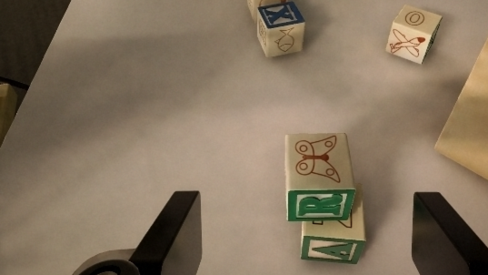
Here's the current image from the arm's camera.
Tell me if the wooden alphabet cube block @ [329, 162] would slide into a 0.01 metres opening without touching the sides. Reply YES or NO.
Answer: NO
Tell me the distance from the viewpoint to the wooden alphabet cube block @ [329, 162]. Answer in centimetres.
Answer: Depth: 18.0 centimetres.
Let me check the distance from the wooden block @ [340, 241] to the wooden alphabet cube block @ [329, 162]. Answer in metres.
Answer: Somewhere around 0.040 metres.
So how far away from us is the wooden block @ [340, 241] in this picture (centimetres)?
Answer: Roughly 18.9 centimetres from the viewpoint.
